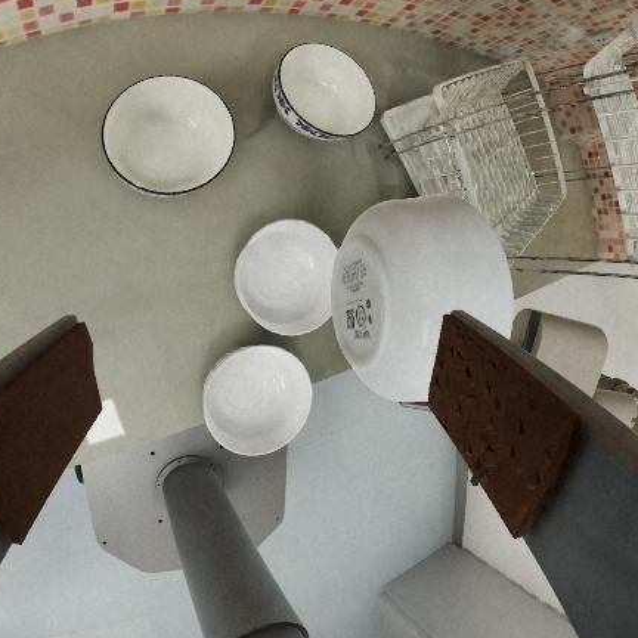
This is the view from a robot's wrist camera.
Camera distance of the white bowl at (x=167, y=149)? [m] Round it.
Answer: It's roughly 0.42 m from the lens.
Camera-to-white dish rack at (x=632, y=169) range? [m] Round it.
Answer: I'd say 0.38 m.
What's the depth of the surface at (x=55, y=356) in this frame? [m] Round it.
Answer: I'd estimate 0.06 m.
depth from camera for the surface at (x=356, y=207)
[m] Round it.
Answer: Somewhere near 0.56 m.
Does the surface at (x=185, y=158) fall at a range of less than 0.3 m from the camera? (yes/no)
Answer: No.
